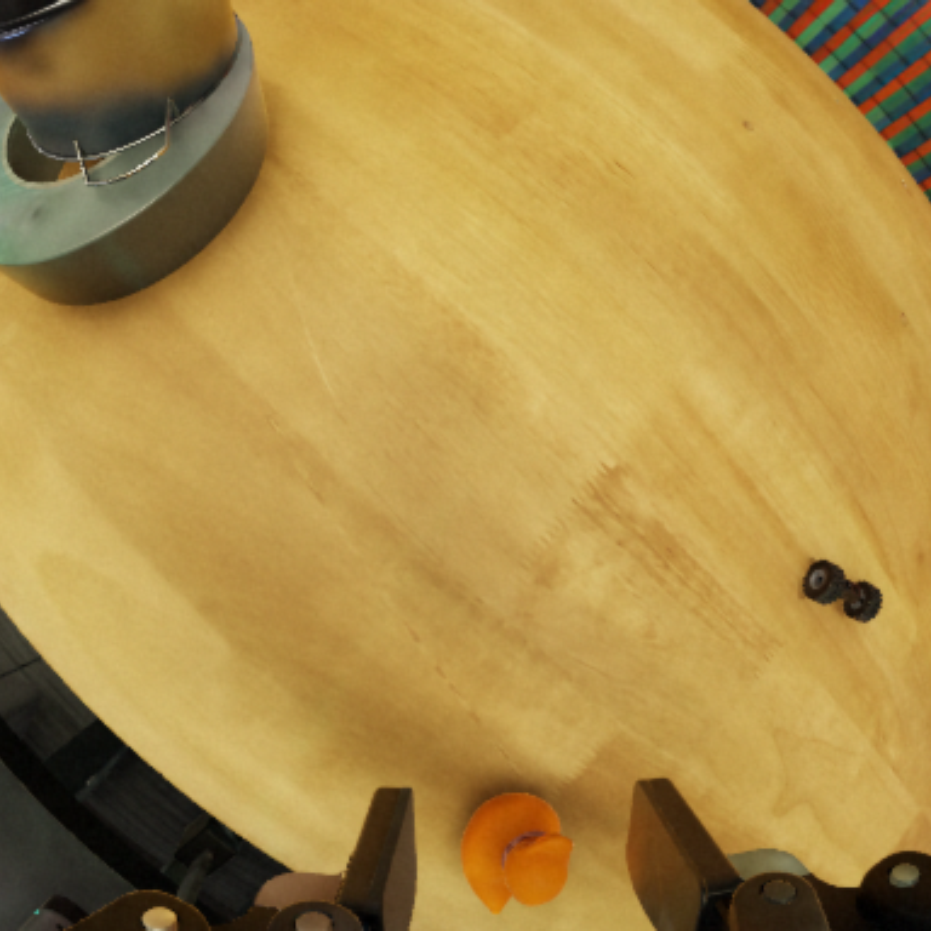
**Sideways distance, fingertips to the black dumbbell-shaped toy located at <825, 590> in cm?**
Estimate: 15.4 cm to the right.

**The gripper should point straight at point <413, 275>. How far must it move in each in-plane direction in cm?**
Move the gripper 3.3 cm to the left and 15.4 cm up.

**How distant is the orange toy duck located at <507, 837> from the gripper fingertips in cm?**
It's 10.1 cm.

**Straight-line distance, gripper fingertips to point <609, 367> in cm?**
17.1 cm.

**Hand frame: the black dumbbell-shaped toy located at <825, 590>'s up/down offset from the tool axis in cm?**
You need 2.2 cm up.

